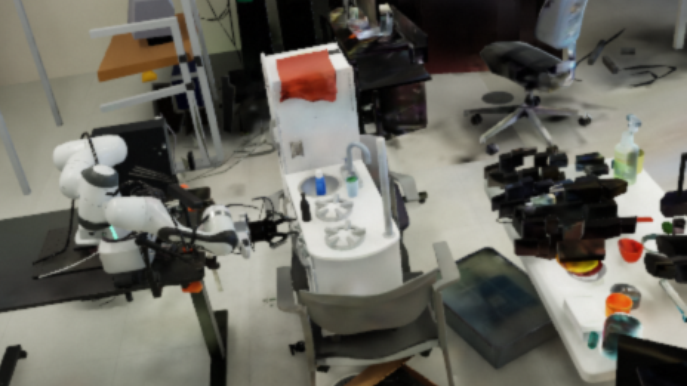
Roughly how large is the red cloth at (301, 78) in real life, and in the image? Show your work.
True size ~ 19.8 cm
Edges: (280, 81), (335, 74)
Size in pixels = sqrt((335 - 280)**2 + (81 - 74)**2) = 55 px
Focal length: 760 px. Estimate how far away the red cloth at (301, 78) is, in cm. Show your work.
Distance = focal length * true size / size in pixels = 760 * 19.8 / 55 = 273.6 cm
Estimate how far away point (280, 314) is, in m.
3.528
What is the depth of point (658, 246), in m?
2.532
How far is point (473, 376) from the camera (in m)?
3.051
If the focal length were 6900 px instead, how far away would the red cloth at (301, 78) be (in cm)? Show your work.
Distance = focal length * true size / size in pixels = 6900 * 19.8 / 55 = 2484.0 cm
